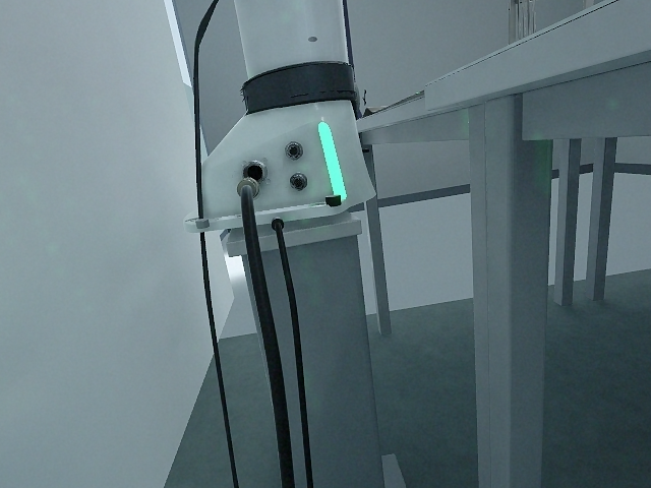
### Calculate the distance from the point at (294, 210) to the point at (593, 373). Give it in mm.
1067

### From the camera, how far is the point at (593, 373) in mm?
982

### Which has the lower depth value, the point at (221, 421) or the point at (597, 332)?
point at (221, 421)

